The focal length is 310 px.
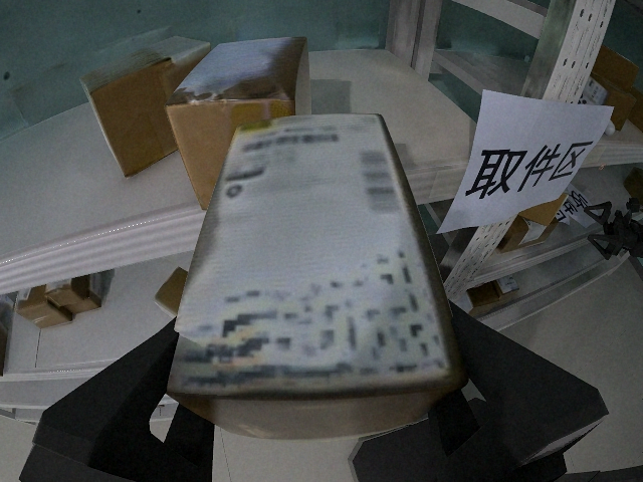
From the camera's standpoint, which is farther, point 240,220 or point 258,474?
point 258,474

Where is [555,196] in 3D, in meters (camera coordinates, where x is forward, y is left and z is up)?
(0.444, -0.417, 0.080)

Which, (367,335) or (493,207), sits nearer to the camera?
(367,335)

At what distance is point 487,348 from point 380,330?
2.8cm

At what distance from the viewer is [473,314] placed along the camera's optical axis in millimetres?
944

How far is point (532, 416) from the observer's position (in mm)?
41

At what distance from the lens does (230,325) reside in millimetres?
78

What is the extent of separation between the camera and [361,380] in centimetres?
6.8

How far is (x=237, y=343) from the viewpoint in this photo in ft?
0.245

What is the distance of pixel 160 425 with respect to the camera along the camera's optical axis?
1145mm

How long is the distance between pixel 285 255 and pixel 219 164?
0.147m

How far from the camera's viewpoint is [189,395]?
0.216 ft

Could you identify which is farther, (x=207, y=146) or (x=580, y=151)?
(x=580, y=151)

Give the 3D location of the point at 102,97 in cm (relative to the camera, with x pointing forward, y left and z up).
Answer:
(21.7, 20.2, 13.2)

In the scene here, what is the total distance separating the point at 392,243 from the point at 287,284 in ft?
0.115

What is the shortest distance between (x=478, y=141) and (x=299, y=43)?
0.200 metres

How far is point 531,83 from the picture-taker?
0.256 metres

